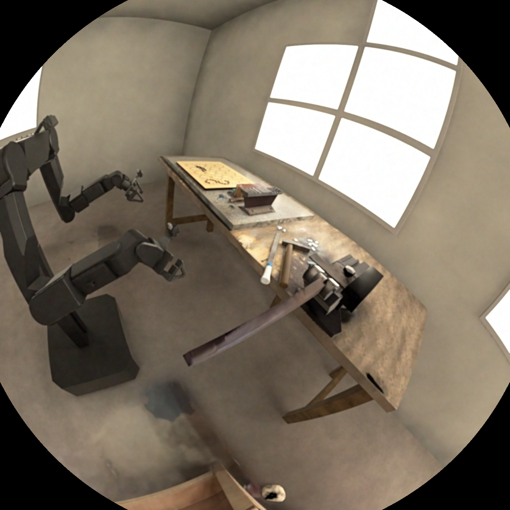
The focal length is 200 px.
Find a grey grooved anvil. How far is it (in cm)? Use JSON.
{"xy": [252, 199], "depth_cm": 92.9}
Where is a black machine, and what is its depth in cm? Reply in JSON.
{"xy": [359, 282], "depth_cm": 56.7}
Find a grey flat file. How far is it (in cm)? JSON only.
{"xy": [272, 254], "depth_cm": 76.9}
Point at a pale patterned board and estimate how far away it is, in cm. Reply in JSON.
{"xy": [218, 170], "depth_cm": 136.7}
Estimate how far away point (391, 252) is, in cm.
102.6
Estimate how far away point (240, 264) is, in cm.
214.4
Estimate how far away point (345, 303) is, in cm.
53.2
